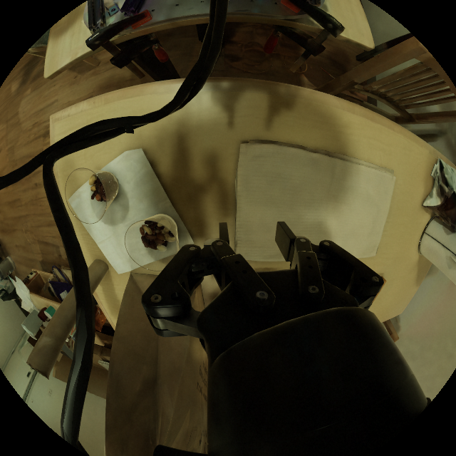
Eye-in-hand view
[INFO] the spot at pixel [386, 144] left-right relation to gripper: right
[INFO] forward reach from the gripper tips to the spot at pixel [61, 177] (inches): 5.4
[INFO] lateral move to align with the spot at pixel [61, 177] (inches): left: 14.0
[INFO] the spot at pixel [386, 144] depth value (inches): 10.1
[INFO] the spot at pixel [250, 189] axial distance ahead of gripper (inches): 5.1
[INFO] in-hand camera vertical offset from the gripper axis to the spot at pixel [61, 177] (inches): up: 2.4
